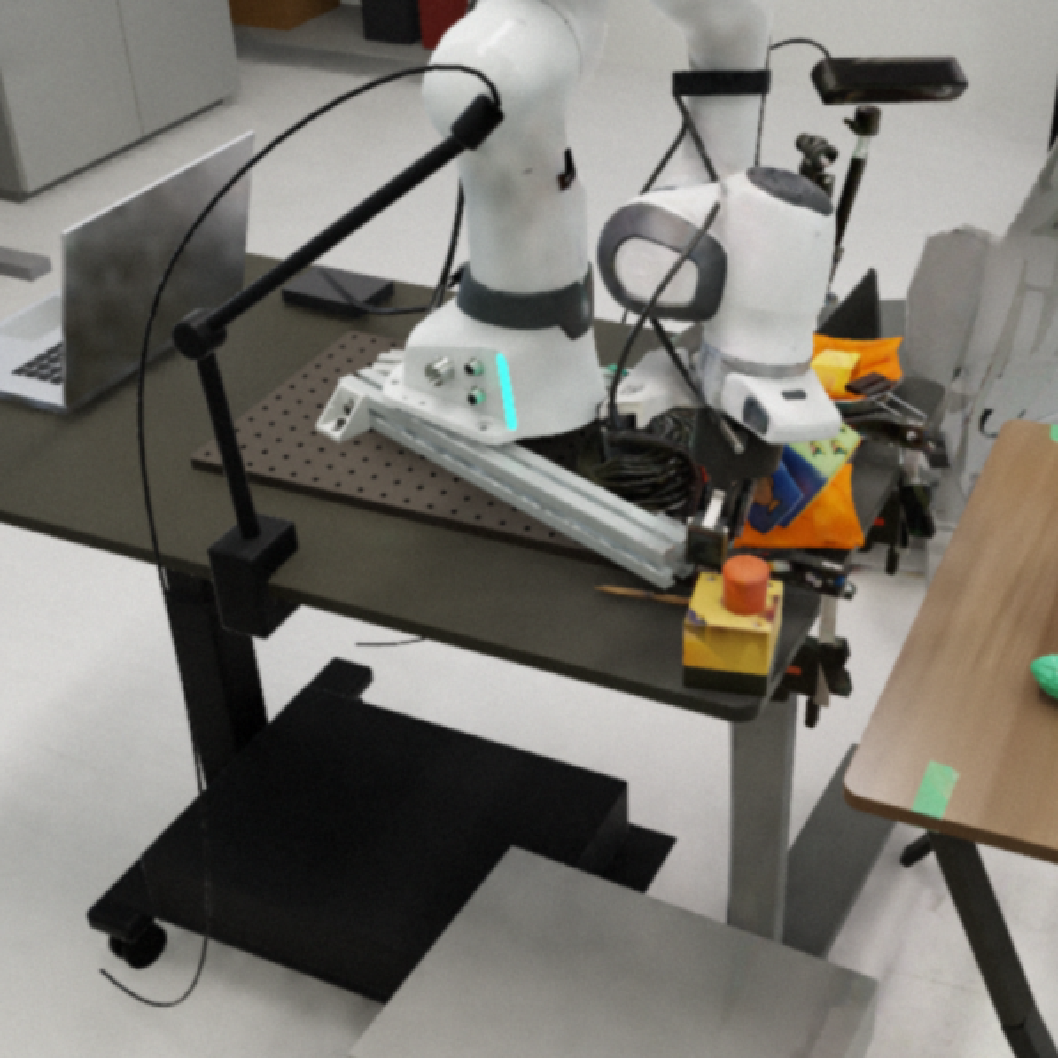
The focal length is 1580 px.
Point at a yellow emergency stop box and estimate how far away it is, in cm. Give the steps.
Position in the image: (745, 635)
Endpoints: (724, 692), (741, 554)
Apparent size = √((741 - 724)² + (692 - 554)²) = 139 px
Physical size ≈ 11.3 cm
Distance = focal length · physical size / apparent size = 1580 · 11.3 / 139 = 128.4 cm
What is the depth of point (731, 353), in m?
1.209
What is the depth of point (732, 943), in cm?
174.2
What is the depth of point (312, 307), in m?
1.861
